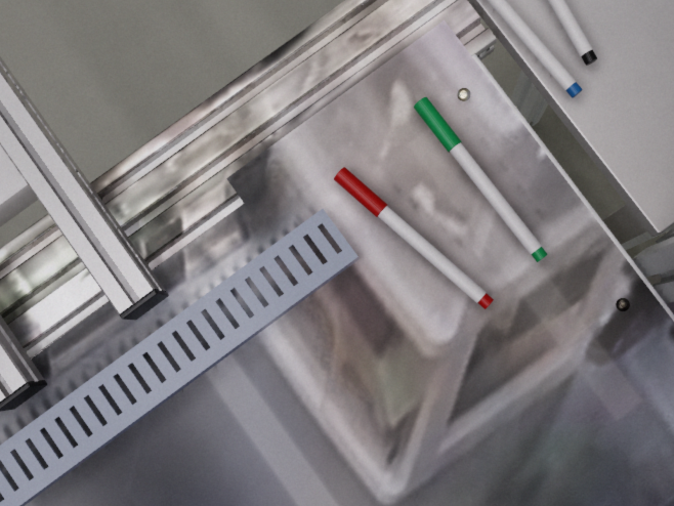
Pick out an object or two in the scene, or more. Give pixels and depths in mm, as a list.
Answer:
- marker pen (532, 44): 637 mm

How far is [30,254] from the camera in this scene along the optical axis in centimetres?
67.7

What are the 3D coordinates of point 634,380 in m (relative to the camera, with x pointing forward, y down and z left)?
(0.616, 0.088, -0.205)

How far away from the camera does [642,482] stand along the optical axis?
1.998 feet

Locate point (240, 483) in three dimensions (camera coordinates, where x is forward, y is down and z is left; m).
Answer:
(0.634, 0.161, 0.067)

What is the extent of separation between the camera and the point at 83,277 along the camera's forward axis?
66.2 centimetres

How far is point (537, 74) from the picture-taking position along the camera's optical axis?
2.114ft

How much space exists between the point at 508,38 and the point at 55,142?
33.1cm

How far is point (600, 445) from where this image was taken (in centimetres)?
61.4

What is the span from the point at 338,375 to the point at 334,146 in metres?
0.162

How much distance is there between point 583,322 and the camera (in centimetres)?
62.4

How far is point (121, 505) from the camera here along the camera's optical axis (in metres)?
0.640

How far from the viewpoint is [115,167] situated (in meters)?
0.668

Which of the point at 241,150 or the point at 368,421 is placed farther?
the point at 241,150

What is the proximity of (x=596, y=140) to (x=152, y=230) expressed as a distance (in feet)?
1.062

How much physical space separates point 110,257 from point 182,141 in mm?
104
